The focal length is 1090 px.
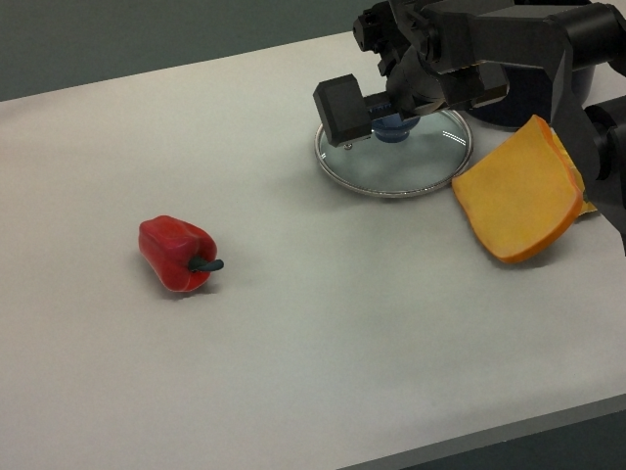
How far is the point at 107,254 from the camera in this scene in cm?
108.8

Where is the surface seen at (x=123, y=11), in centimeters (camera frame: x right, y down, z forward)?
(-48.0, -56.7, 276.9)

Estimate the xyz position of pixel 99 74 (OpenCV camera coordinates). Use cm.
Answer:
(-50.5, -37.8, 257.9)

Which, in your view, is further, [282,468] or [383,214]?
[383,214]

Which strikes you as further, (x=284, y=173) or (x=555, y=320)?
(x=284, y=173)

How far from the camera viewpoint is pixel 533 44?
74.2cm

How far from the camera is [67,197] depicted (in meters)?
1.152

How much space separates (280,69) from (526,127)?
33.9cm

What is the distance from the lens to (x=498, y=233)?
105.1cm

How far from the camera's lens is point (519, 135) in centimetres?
108.7

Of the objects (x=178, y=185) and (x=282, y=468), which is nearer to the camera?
(x=282, y=468)

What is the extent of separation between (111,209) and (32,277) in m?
0.114

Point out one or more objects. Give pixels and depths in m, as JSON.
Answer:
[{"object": "red bell pepper", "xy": [180, 267], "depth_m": 1.011}]

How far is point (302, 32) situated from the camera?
2659 millimetres

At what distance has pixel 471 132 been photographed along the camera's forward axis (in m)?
1.177

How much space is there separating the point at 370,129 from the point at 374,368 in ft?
0.743

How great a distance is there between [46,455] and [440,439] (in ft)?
1.090

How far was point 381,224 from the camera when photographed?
1097 millimetres
